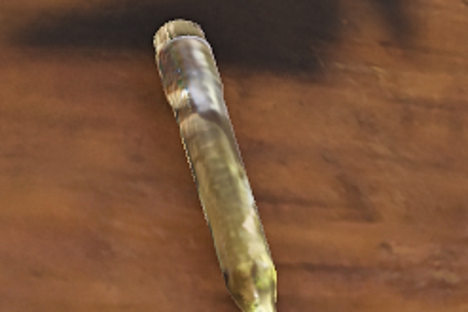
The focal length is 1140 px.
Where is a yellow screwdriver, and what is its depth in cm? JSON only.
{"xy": [201, 140], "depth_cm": 27.4}
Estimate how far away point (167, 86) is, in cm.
28.7
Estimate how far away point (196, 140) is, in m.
0.275
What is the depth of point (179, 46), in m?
0.289
